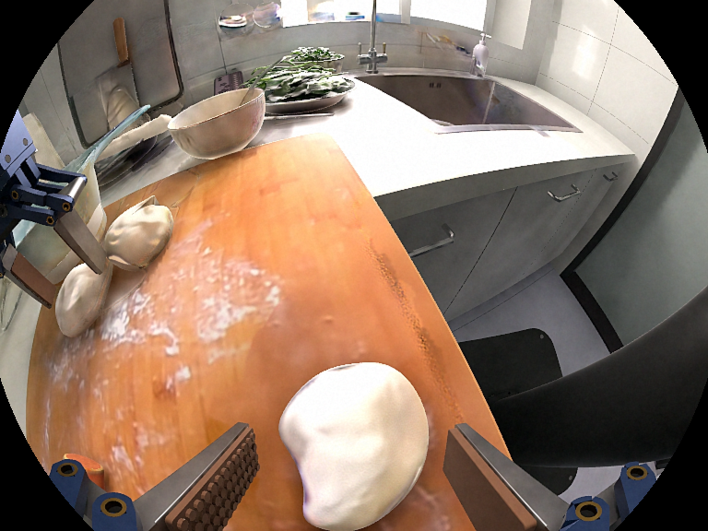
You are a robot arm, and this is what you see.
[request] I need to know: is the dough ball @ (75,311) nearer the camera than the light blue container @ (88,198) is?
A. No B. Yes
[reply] B.
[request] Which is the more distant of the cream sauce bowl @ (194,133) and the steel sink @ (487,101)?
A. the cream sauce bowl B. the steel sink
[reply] B.
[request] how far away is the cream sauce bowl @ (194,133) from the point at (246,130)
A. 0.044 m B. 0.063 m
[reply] B.
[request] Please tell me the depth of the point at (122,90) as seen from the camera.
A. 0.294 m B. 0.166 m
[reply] A.
